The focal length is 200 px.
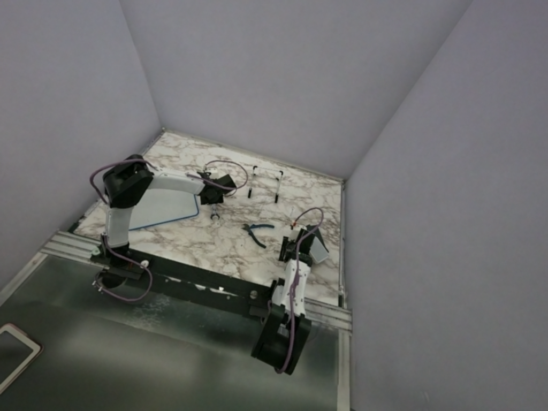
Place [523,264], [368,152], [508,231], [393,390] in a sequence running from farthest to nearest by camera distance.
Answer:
[368,152]
[393,390]
[508,231]
[523,264]

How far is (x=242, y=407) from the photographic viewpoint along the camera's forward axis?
0.619m

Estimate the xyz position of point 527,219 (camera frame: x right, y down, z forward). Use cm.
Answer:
(44.0, 2.5, 35.5)

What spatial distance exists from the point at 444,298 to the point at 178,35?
4.217 feet

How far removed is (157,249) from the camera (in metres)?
0.837

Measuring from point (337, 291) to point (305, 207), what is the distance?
432mm

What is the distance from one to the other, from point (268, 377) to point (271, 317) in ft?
1.356

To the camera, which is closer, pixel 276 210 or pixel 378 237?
pixel 378 237

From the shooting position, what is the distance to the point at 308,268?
585mm

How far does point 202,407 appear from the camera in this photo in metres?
0.604

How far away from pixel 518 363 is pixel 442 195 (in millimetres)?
359

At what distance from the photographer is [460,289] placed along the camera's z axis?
1.428 ft

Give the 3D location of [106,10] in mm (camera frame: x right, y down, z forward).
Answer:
(-637, -740, 776)

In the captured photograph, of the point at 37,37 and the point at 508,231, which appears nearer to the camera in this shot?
the point at 508,231

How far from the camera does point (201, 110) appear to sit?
43.93 inches

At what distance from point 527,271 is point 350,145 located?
862mm

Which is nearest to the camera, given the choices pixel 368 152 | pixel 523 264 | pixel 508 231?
pixel 523 264

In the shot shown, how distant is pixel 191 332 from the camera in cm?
70.1

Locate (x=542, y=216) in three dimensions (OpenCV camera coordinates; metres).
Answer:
(0.442, 0.018, 0.337)

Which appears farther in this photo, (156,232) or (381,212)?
(156,232)

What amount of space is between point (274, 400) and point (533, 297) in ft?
2.284

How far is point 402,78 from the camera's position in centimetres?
80.5

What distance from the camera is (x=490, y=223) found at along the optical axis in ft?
1.347
